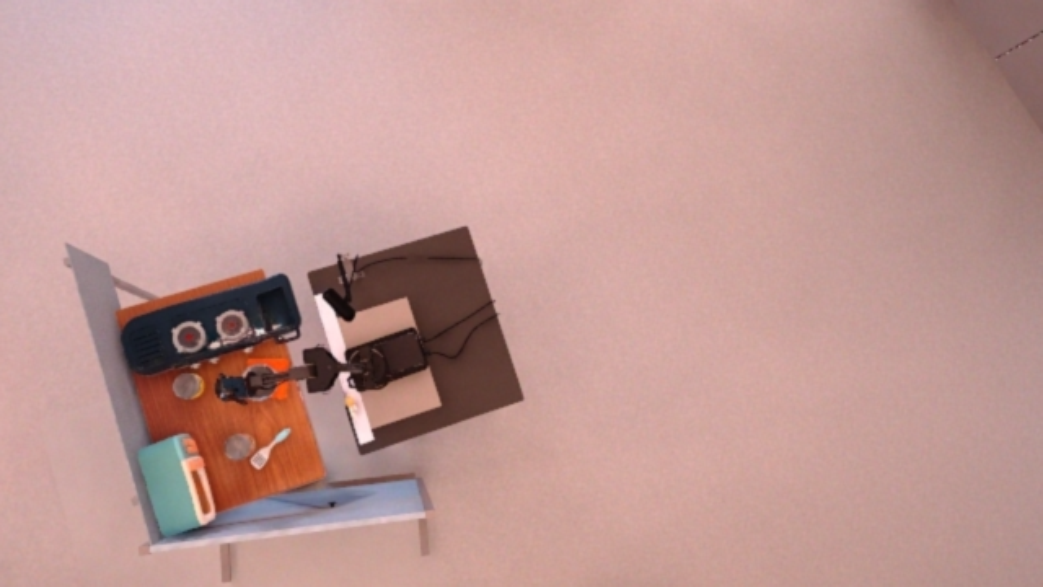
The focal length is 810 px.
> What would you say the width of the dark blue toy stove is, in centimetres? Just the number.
17
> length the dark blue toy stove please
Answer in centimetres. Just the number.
45
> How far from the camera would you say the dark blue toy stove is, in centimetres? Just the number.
212
